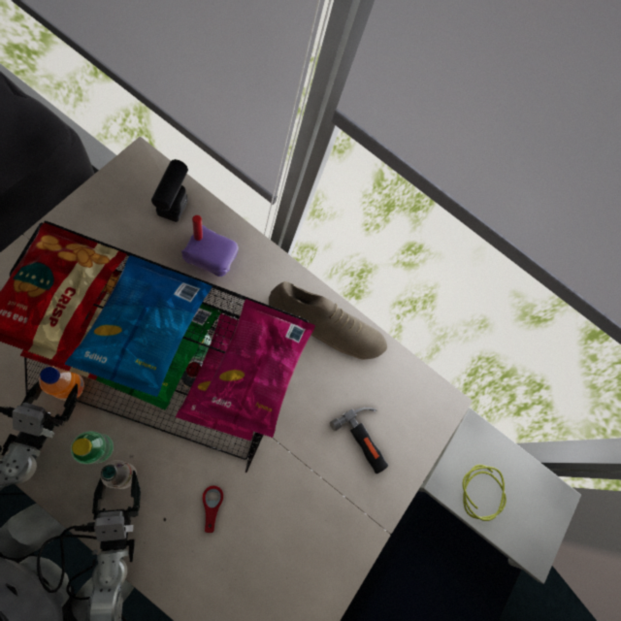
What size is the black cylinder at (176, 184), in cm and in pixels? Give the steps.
Actual size ~ 15.7 cm
Edge pixels: (161, 217), (186, 164)
Apparent size = sqrt((186 - 161)**2 + (217 - 164)**2) = 59 px
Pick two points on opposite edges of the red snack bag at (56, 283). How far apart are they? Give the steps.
Actual size ~ 20.7 cm
Edge pixels: (18, 348), (84, 238)
Apparent size = sqrt((84 - 18)**2 + (348 - 238)**2) = 128 px
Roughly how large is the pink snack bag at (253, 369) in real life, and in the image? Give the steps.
Actual size ~ 20.7 cm
Edge pixels: (233, 423), (277, 310)
Apparent size = sqrt((277 - 233)**2 + (423 - 310)**2) = 121 px
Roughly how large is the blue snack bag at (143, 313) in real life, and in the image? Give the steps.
Actual size ~ 20.5 cm
Edge pixels: (110, 380), (166, 269)
Apparent size = sqrt((166 - 110)**2 + (380 - 269)**2) = 124 px
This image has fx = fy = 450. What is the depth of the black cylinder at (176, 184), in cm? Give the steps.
Depth = focal length * actual size / apparent size = 450 * 15.7 / 59 = 119.7 cm
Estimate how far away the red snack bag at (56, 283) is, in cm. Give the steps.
Depth = focal length * actual size / apparent size = 450 * 20.7 / 128 = 72.8 cm
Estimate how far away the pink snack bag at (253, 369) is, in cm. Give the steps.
Depth = focal length * actual size / apparent size = 450 * 20.7 / 121 = 77.0 cm
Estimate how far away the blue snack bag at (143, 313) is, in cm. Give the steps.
Depth = focal length * actual size / apparent size = 450 * 20.5 / 124 = 74.4 cm
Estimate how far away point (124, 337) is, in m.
0.712
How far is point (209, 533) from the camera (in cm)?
100.4
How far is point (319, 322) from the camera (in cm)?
110.5
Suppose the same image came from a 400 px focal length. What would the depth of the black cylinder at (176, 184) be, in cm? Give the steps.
Depth = focal length * actual size / apparent size = 400 * 15.7 / 59 = 106.4 cm
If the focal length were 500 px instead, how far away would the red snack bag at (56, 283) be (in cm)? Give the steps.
Depth = focal length * actual size / apparent size = 500 * 20.7 / 128 = 80.9 cm
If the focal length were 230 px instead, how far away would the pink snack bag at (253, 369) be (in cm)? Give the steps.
Depth = focal length * actual size / apparent size = 230 * 20.7 / 121 = 39.3 cm
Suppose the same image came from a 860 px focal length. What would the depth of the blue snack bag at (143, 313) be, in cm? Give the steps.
Depth = focal length * actual size / apparent size = 860 * 20.5 / 124 = 142.2 cm
